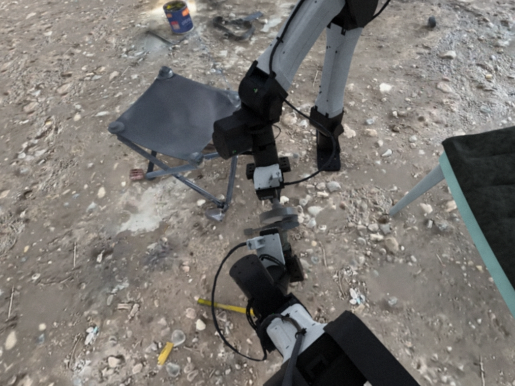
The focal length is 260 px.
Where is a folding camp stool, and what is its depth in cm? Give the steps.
Location: (171, 122)
Edge pixels: (165, 174), (203, 83)
Span in pixels = sqrt((203 - 165)**2 + (174 - 83)**2) = 99 px
Real span ~ 27.8 cm
Distance = focal length * real span / span in pixels = 260 * 27.8 / 99 = 73.0 cm
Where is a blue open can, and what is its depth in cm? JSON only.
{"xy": [180, 17], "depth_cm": 111.8}
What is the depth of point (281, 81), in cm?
46.7
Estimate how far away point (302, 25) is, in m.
0.437
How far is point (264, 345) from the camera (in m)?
0.394
